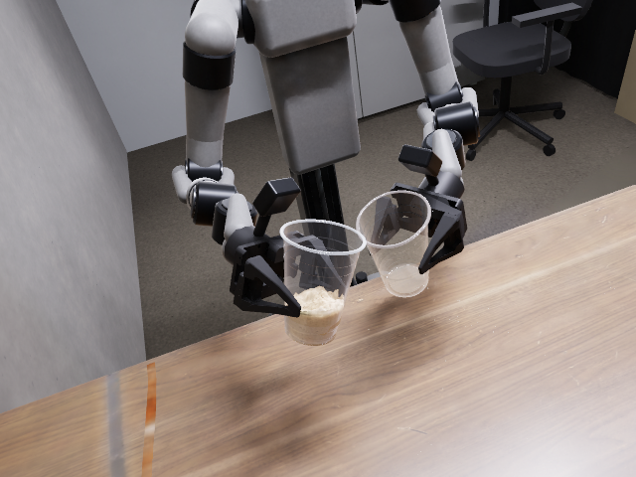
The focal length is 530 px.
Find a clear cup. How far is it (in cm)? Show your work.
Pixel: (314, 247)
Endpoints: (323, 220), (323, 343)
Size in the image = 343 - 220 = 123 px
True size ≈ 14.1 cm
Distance from the camera = focal length × true size / size in the image = 530 × 14.1 / 123 = 60.8 cm
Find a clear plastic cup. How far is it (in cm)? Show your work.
Pixel: (382, 242)
Endpoints: (381, 194), (427, 284)
Size in the image = √((427 - 381)² + (284 - 194)²) = 101 px
True size ≈ 13.6 cm
Distance from the camera = focal length × true size / size in the image = 530 × 13.6 / 101 = 71.4 cm
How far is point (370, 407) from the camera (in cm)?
71.1
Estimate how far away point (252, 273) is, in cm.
58.5
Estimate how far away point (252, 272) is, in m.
0.585
